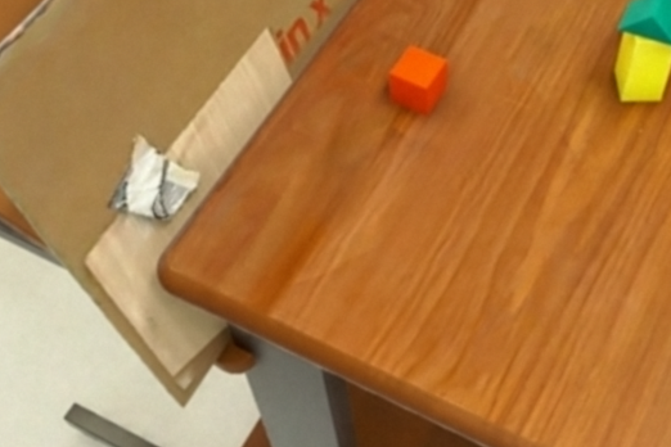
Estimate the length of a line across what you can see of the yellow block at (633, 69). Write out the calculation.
Physical span: about 3.9 cm
Edges: (615, 64), (667, 79)
Span in pixels = sqrt((667 - 615)^2 + (79 - 64)^2) = 54 px
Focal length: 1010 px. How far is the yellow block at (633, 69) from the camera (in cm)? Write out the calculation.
Distance = focal length * physical span / span in pixels = 1010 * 3.9 / 54 = 72.9 cm
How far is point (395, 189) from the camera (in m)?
0.669
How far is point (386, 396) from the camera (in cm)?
60.0
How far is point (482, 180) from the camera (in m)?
0.672
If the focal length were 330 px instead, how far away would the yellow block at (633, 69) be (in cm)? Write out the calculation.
Distance = focal length * physical span / span in pixels = 330 * 3.9 / 54 = 23.8 cm
